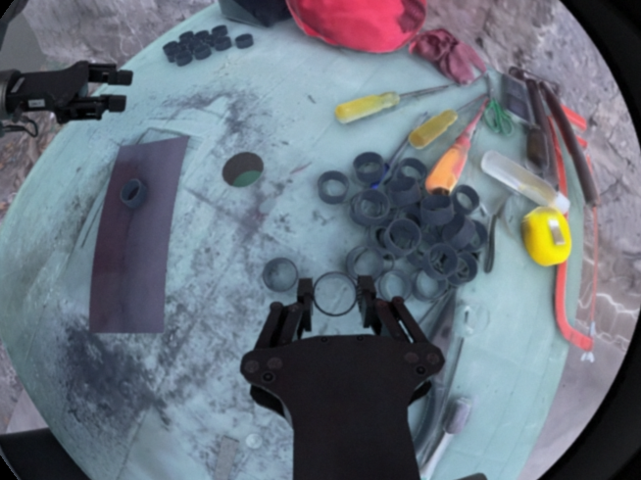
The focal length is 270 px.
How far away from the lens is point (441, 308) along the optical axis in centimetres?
22.4

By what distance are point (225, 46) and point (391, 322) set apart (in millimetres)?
464

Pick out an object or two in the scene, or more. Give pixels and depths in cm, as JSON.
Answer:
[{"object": "grey keypad phone", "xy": [519, 109], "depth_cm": 30.6}, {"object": "sandpaper sheet", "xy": [127, 287], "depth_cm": 22.7}, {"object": "yellow tape measure", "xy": [545, 236], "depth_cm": 21.5}, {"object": "translucent little bottle", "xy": [531, 184], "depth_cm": 24.3}, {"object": "dark brown rod", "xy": [555, 105], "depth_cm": 27.9}, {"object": "dark ring", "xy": [325, 276], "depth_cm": 17.9}]

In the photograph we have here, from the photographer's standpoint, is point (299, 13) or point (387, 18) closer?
point (387, 18)

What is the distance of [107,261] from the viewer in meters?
0.234

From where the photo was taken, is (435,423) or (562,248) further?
(562,248)

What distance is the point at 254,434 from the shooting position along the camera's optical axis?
0.608 feet

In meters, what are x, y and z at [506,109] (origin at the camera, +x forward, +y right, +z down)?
(0.303, 0.271, -0.192)

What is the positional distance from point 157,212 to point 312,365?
0.786ft

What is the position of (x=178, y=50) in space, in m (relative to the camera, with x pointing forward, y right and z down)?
(0.356, -0.254, -0.332)

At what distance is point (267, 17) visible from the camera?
35.8cm

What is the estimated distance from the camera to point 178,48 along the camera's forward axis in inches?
13.85

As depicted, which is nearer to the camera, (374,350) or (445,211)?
(374,350)

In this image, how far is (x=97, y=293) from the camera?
8.69 inches

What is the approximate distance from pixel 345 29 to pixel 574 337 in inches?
19.40

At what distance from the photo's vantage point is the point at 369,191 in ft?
0.768

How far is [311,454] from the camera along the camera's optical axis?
7.3 centimetres

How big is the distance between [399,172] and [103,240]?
1.088 ft
